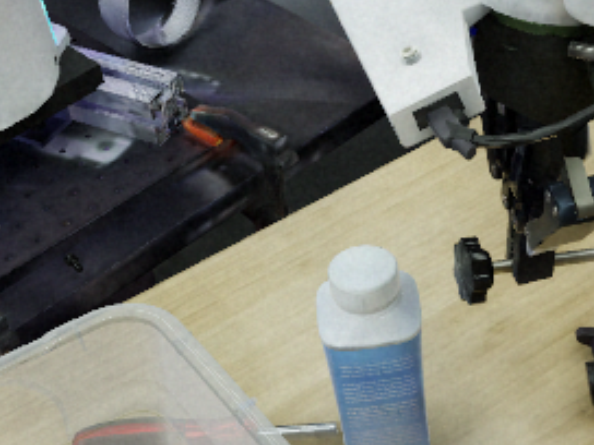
Judging by eye, the spot at pixel (566,123) is 542 mm from the camera.
Relative to the camera, the spot at pixel (544,385) sits at a depth of 893 mm.
In this image, the depth of the spot at pixel (413,402) is roughly 817 mm.
The depth of the spot at pixel (182,107) is 1164 mm.
The spot at pixel (221,62) sits 1254 mm from the camera.
